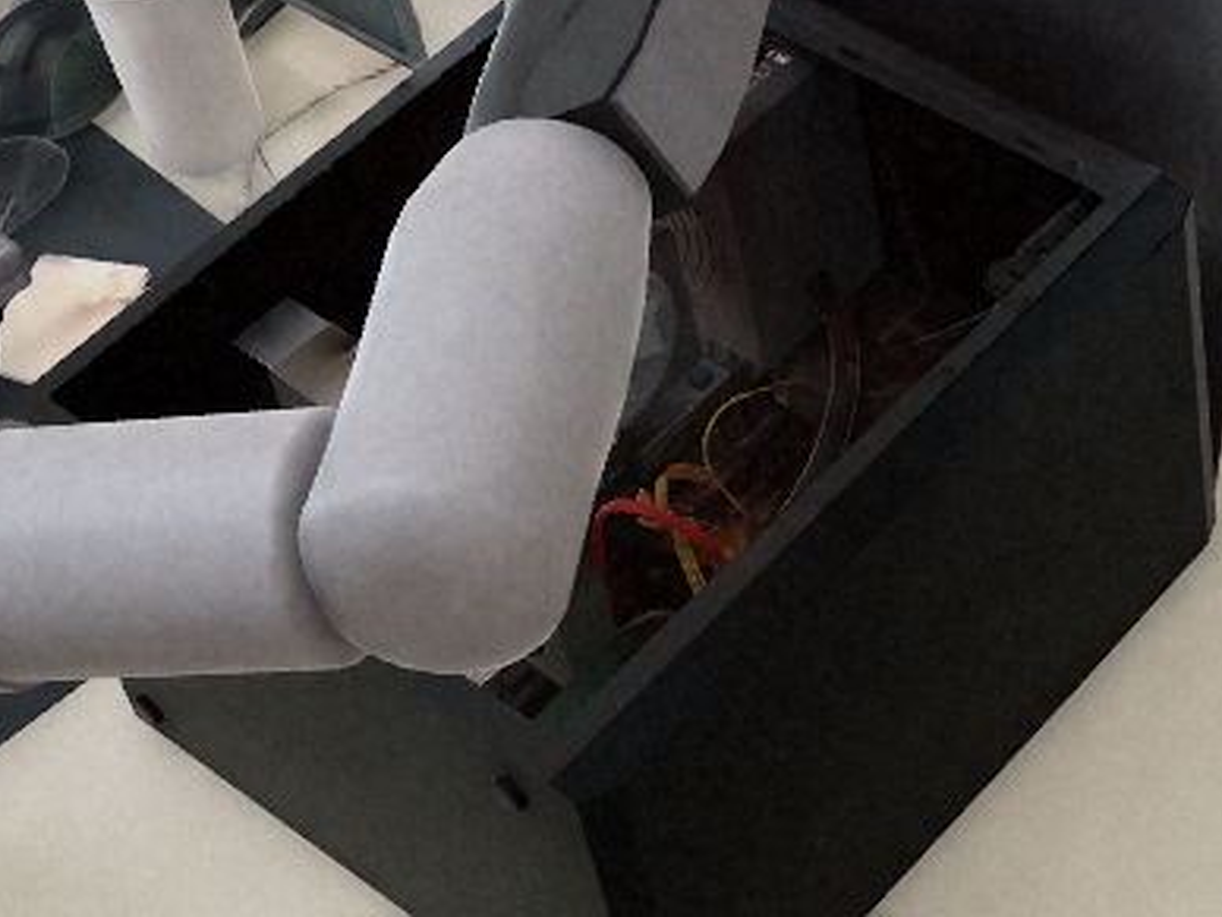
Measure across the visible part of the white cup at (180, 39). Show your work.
True size ≈ 6.8 cm
Edges: (112, 62), (233, 22)
Size in pixels = √((233 − 112)² + (62 − 22)²) = 127 px
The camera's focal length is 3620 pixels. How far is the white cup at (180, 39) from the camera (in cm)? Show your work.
Distance from the camera = focal length × true size ÷ size in pixels = 3620 × 6.8 ÷ 127 = 193.8 cm
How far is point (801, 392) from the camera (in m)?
1.772
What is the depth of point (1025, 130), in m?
1.636
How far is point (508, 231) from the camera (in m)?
1.178
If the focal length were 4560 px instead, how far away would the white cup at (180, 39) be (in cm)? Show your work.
Distance from the camera = focal length × true size ÷ size in pixels = 4560 × 6.8 ÷ 127 = 244.2 cm
